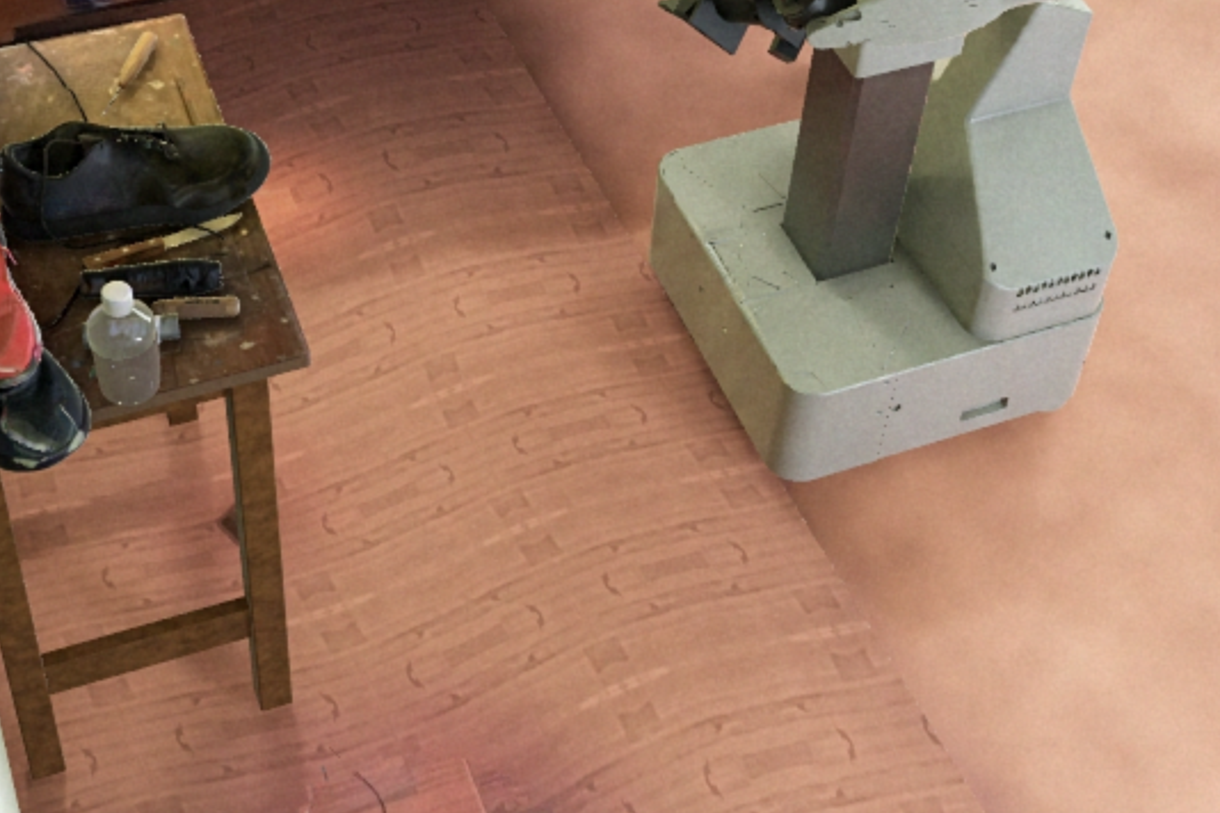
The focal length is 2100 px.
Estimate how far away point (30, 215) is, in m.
2.26
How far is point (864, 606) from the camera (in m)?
2.84
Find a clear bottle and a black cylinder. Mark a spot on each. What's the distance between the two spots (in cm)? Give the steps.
Clear bottle: at (122, 355), depth ≈ 207.4 cm
Black cylinder: at (147, 282), depth ≈ 221.9 cm
Gap in the image plane ≈ 6.5 cm
Depth gap = 221.9 - 207.4 = 14.5 cm
Distance = √(gap in the image plane² + depth gap²) = √(6.5² + 14.5²) = 15.9 cm
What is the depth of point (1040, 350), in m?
2.92
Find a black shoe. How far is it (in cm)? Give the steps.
Location: (126, 174)
Edge pixels: (125, 127), (137, 227)
Size in the image = √((137 - 125)² + (227 - 127)²) = 101 px
True size ≈ 11.5 cm
Distance = focal length × true size / size in the image = 2100 × 11.5 / 101 = 239.1 cm
